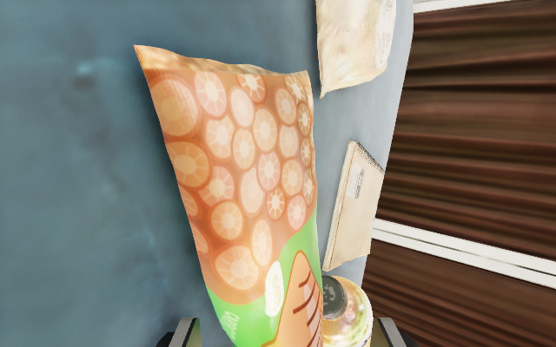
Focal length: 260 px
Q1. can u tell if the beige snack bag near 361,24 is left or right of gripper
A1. Right!

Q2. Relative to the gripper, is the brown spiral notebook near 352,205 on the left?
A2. No

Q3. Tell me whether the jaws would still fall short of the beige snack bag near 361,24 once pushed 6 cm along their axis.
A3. Yes

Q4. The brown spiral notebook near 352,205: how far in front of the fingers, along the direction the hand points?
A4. 210 mm or so.

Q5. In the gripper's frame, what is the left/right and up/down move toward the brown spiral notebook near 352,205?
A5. It's 90 mm right and 26 mm down.

